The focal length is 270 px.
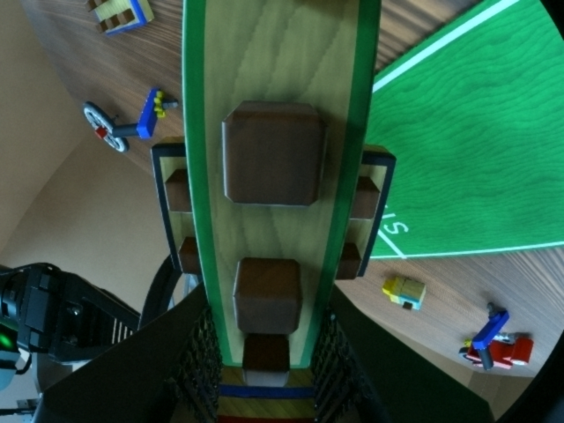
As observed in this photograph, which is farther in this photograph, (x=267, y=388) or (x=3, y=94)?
(x=3, y=94)

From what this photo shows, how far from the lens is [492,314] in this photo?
0.860ft

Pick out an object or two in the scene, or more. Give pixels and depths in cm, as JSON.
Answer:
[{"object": "wooden block", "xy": [304, 158], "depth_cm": 3.3}, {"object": "geared crank", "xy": [144, 127], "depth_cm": 26.9}, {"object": "cube", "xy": [410, 293], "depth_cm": 33.9}, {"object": "big wheel", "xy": [100, 129], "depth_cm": 44.1}]

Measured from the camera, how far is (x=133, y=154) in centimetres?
65.7

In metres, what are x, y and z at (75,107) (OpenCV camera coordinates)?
(-0.654, -0.328, 0.620)

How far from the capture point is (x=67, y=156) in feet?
2.258

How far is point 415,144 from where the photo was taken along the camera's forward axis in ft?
0.552

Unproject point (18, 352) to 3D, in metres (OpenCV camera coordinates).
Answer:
(-0.249, 0.133, 0.135)

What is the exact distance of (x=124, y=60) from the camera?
280 mm

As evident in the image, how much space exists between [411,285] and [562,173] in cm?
27.8

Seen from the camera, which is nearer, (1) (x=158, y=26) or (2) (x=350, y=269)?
(2) (x=350, y=269)

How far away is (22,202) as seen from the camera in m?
0.569

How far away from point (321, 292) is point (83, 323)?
0.590ft

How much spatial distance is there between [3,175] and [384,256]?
3.165 ft

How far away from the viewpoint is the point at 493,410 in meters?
0.448

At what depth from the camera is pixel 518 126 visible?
106mm

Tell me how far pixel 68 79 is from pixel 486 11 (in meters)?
0.800

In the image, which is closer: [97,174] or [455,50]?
[455,50]
